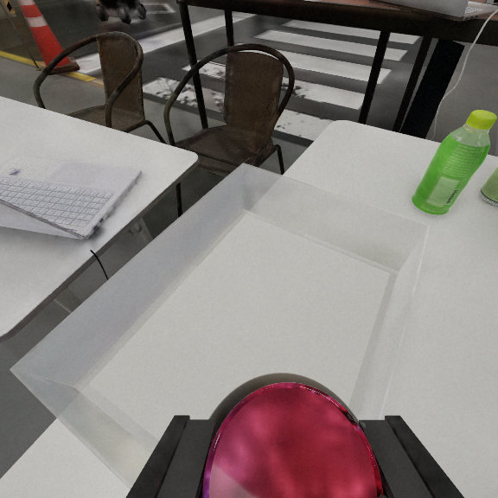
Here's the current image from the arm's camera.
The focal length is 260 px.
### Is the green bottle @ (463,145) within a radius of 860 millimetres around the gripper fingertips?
Yes

